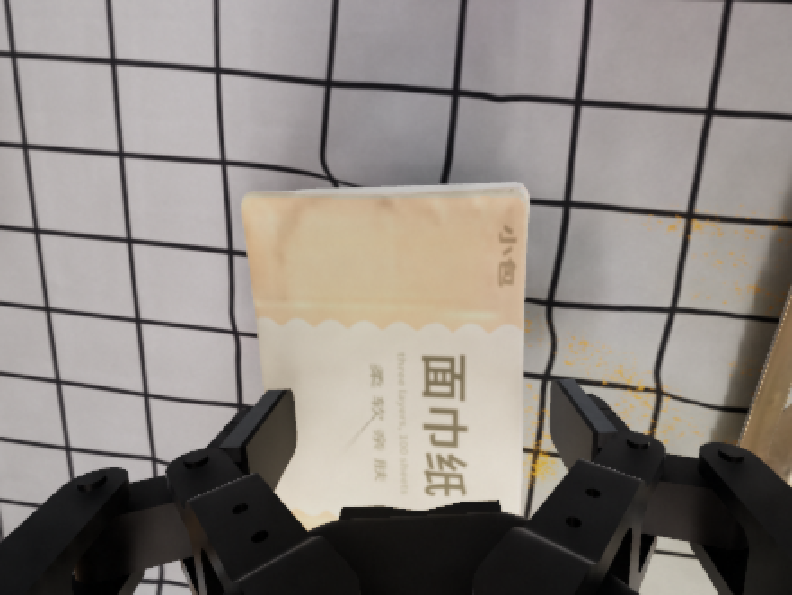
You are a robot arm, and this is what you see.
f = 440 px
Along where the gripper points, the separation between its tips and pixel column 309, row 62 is 2 inches.
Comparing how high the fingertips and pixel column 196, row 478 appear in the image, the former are higher.
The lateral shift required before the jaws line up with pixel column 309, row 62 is 2 inches to the left.
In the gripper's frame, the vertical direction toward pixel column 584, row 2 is up.
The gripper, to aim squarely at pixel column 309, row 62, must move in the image up.
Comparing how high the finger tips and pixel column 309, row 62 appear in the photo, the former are lower.
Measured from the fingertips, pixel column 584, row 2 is 6 inches away.
